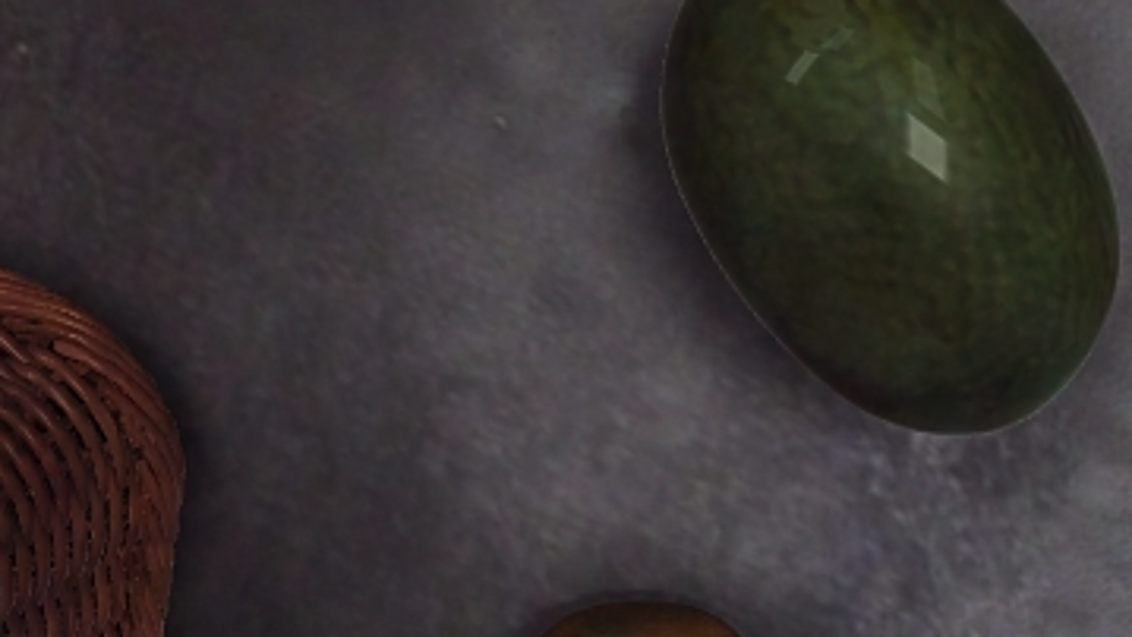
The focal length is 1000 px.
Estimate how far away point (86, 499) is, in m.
0.177
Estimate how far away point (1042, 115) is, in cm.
12.5
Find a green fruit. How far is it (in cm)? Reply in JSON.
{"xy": [840, 146], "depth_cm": 12.2}
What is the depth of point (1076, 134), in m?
0.129
